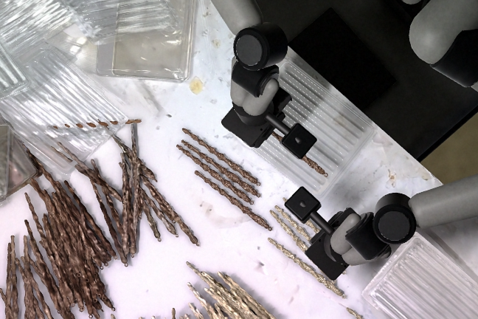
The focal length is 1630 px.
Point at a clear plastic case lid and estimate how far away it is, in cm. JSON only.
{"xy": [164, 60], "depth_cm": 266.6}
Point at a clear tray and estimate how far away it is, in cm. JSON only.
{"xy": [85, 13], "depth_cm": 266.9}
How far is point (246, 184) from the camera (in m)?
2.66
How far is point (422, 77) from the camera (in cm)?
322.0
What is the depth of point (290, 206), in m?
2.51
